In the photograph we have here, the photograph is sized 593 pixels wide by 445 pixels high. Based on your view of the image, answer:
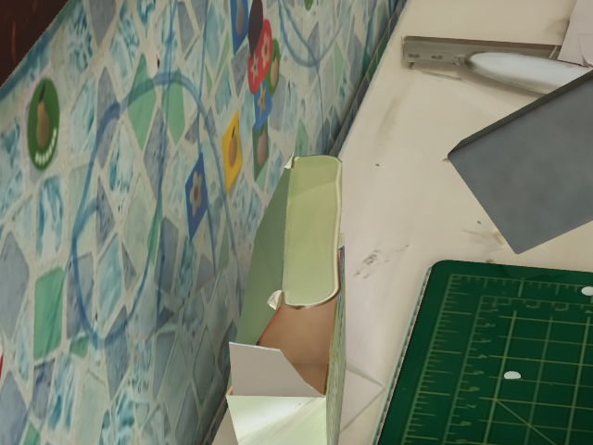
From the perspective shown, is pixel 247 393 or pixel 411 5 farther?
pixel 411 5

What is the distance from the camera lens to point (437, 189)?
2.692 ft

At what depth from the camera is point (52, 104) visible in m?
0.531

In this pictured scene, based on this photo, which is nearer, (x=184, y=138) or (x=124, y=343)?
(x=124, y=343)

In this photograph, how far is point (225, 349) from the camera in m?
0.724

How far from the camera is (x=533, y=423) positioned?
0.675 meters

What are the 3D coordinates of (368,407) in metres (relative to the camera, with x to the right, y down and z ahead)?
(0.024, 0.061, 0.692)

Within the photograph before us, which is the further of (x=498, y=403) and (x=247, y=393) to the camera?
(x=498, y=403)

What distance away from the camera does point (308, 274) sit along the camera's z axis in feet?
1.991

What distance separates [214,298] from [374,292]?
0.075 meters

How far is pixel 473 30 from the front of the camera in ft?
3.119

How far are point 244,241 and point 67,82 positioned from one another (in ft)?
0.675

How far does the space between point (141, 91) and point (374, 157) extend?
0.254m

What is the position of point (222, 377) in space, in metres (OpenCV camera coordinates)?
(-0.025, 0.053, 0.723)

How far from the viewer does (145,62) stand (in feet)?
1.987

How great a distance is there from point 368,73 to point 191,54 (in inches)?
11.74

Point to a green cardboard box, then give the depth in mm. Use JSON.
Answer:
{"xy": [300, 245], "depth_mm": 622}

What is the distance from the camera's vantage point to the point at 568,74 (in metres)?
0.877
